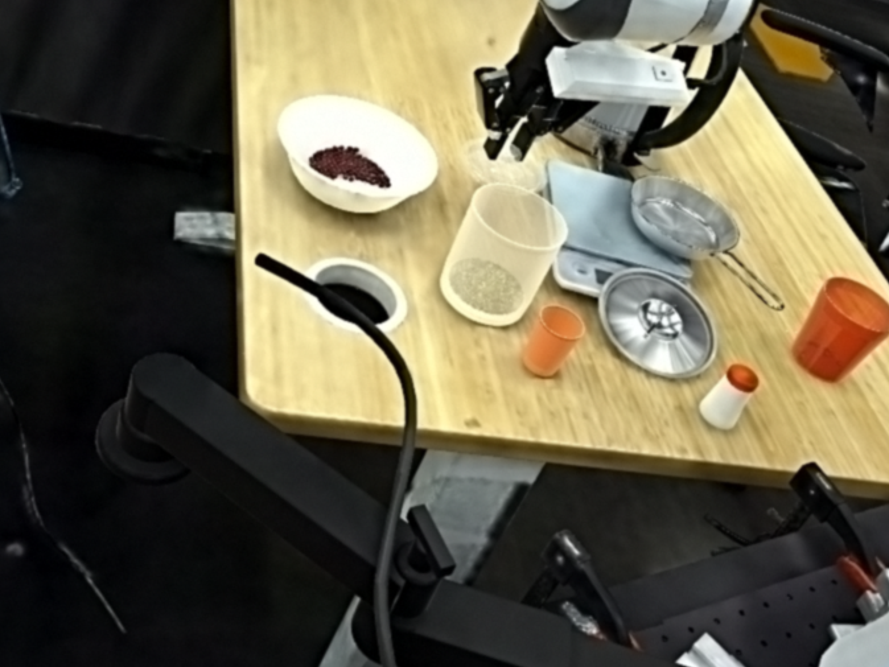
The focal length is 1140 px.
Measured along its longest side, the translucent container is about 0.13 m.
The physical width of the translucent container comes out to 0.08 m.
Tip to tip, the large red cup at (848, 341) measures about 0.10 m.
